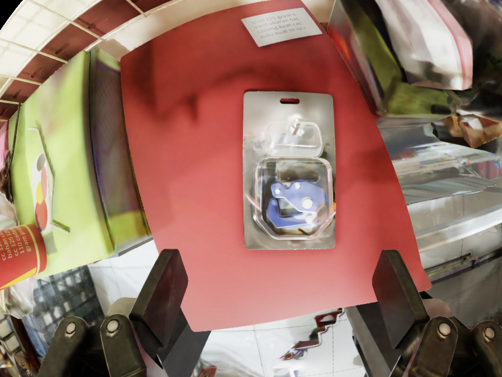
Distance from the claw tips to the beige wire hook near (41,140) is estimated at 25.1 cm.
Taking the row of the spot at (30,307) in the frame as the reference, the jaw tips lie above it.
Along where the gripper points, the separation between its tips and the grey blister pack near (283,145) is 8.4 cm.
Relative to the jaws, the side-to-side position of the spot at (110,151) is 15.9 cm left.
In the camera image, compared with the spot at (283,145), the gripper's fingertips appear lower.
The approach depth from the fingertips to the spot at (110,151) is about 9.2 cm.
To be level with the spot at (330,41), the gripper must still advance 15.6 cm.
